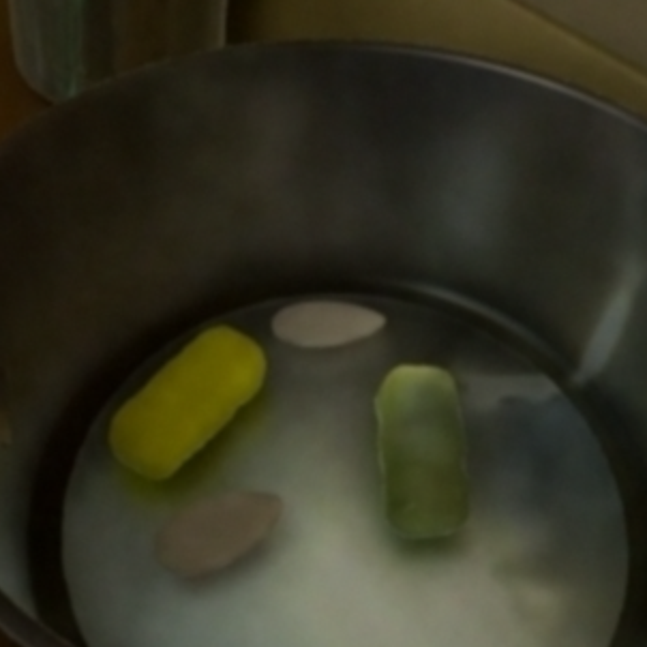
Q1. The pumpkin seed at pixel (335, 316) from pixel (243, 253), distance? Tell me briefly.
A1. 17 mm

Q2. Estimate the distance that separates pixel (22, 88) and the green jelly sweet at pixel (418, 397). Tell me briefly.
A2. Around 112 mm, point to point.

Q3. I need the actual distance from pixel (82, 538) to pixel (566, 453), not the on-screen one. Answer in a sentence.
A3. It comes to 64 mm.

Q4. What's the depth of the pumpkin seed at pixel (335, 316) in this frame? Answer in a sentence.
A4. It's about 115 mm away.

